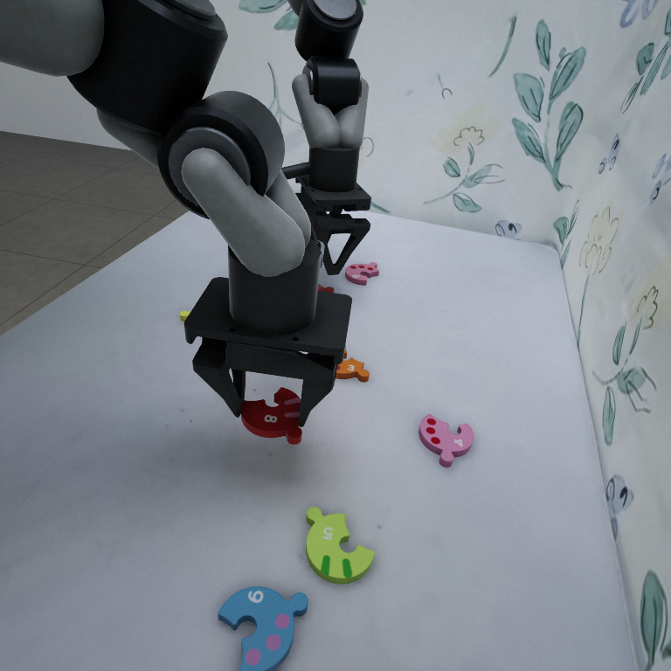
Could you tell me how far apart point <320, 169> and point <179, 21> really are?
Answer:
329 millimetres.
Okay, point <293, 373> versus point <179, 21>: which one's closer to the camera?
Answer:
Point <179, 21>.
Which object has the greater depth, point <286, 371> or point <320, 169>?
Answer:
Point <320, 169>.
Quick sanity check: point <357, 93> more than 310 millimetres out from the camera? Answer yes or no.
Answer:
Yes.
Which object has the greater depth, point <266, 155> or point <288, 621>?
Answer:
Point <288, 621>.
Please compute the straight-line distance between point <288, 621> and point <293, 373>.
Answer:
153 millimetres.
